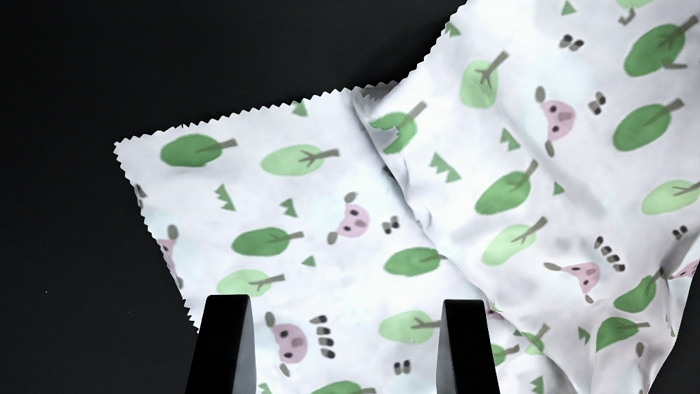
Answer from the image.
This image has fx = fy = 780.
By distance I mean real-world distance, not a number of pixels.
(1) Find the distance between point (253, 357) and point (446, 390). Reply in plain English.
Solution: Measured in 3D, the distance from point (253, 357) to point (446, 390) is 0.03 m.
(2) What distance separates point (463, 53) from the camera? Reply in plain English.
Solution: From the lens, point (463, 53) is about 0.22 m away.
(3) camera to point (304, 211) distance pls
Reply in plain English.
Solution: The depth at point (304, 211) is 0.26 m.
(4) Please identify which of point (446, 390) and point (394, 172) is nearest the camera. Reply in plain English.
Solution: In this photo, of point (446, 390) and point (394, 172), the one closer to the camera is point (446, 390).
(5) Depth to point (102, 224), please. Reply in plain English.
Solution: The distance between the lens and point (102, 224) is 0.26 m.
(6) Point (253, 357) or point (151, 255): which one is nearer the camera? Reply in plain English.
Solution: Looking at point (253, 357) and point (151, 255), the camera sits closer to point (253, 357).
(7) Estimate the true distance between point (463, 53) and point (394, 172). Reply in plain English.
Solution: Between point (463, 53) and point (394, 172), the distance is 0.04 m.
